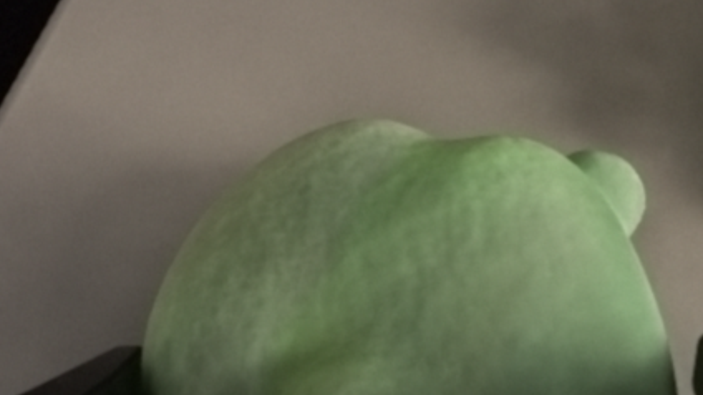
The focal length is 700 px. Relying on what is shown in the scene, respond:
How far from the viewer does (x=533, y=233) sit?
91 millimetres

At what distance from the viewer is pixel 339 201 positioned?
0.098 metres

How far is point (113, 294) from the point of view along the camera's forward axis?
15.6 centimetres

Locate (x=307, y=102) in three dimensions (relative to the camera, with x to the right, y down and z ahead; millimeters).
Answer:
(-11, -24, 179)

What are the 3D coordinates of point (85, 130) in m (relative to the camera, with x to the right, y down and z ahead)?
(-0.066, -0.016, 0.176)

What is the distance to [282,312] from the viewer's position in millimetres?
93

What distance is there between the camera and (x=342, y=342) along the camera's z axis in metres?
0.088

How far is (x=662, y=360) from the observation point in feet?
0.327

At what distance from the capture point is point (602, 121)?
0.175 metres

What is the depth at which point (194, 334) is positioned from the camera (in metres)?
0.094

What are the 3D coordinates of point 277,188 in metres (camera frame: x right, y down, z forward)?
(-0.010, -0.001, 0.100)

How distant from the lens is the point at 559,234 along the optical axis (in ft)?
0.304
